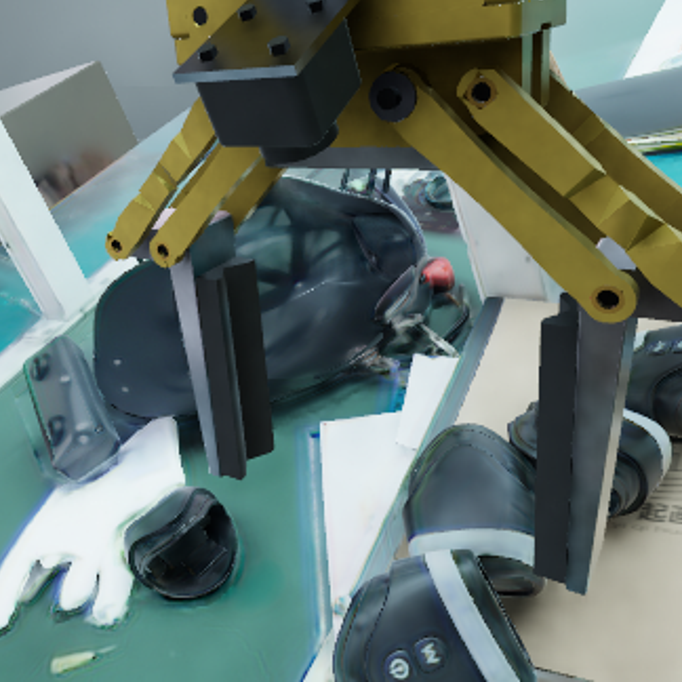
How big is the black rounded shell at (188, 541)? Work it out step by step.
Real span ≈ 5.5 cm
Edges: (141, 582), (227, 510)
Span in the image = sqrt((227 - 141)^2 + (582 - 510)^2) = 112 px
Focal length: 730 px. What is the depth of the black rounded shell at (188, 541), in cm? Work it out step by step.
Depth = focal length * real span / span in the image = 730 * 5.5 / 112 = 35.8 cm
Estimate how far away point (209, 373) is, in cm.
22.2
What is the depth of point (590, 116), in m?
0.160
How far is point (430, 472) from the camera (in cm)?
28.5
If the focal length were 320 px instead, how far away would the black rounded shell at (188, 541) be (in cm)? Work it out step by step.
Depth = focal length * real span / span in the image = 320 * 5.5 / 112 = 15.7 cm
